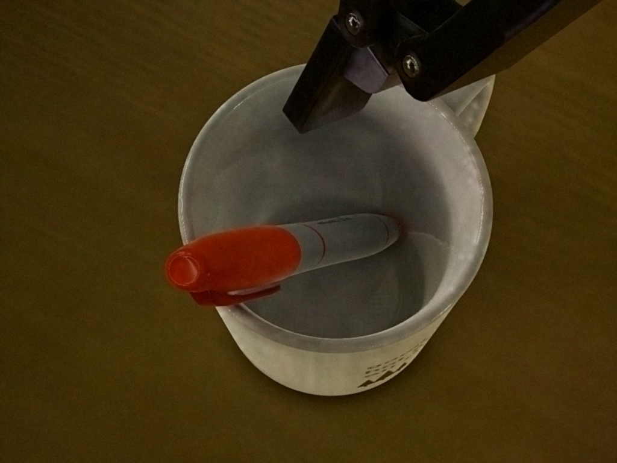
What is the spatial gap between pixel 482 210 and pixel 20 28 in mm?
214

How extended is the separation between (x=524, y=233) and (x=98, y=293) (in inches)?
6.02

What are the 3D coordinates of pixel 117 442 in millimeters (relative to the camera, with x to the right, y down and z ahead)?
(-65, 72, 587)

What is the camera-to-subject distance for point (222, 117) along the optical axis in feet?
1.749

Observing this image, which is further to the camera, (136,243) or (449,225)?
(136,243)

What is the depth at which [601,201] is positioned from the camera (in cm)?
62.1

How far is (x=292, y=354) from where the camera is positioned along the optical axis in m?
0.519

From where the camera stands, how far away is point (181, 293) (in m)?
0.607

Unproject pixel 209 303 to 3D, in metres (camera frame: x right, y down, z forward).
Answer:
(-0.028, 0.020, 0.490)

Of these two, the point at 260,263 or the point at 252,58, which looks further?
the point at 252,58

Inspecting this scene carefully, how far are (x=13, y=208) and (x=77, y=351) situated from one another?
0.195 feet

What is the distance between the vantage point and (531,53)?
64.2 cm

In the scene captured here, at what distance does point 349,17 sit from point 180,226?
0.493ft

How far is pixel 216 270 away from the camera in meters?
0.481

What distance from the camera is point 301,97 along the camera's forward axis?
0.414 metres

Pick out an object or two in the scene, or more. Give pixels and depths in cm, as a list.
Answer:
- marker (322,243): 53.5 cm

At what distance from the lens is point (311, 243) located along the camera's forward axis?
1.735 ft

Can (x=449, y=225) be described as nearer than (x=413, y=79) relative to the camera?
No
